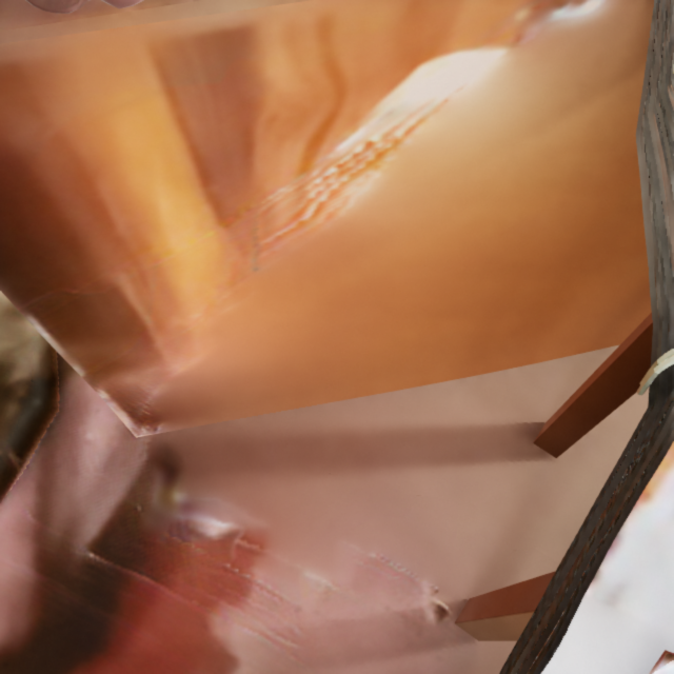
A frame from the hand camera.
<question>Would you say the spot at pixel 657,486 lies more than 20 cm from where the camera is? Answer yes or no.</question>
<answer>Yes</answer>
<question>In this picture, how far from the camera is the spot at pixel 608,496 in cm?</question>
<answer>32.8 cm</answer>
<question>the spot at pixel 17,389 vs the spot at pixel 632,562, which is further away</question>
<answer>The spot at pixel 17,389</answer>
<question>Estimate the distance between the camera and the spot at pixel 38,434. In cm, please.</question>
<answer>109.3 cm</answer>
<question>Roughly how far is the spot at pixel 608,496 from the spot at pixel 34,367 in the actual scene in cm?</question>
<answer>92.6 cm</answer>
<question>How far is the spot at pixel 636,631 away from the spot at pixel 657,486 in cm?</question>
<answer>4.7 cm</answer>
<question>Which one's further back, the spot at pixel 636,631 or the spot at pixel 34,367?</question>
<answer>The spot at pixel 34,367</answer>
<question>Distance from the spot at pixel 38,434 to the spot at pixel 632,562 in cm?</question>
<answer>97.3 cm</answer>
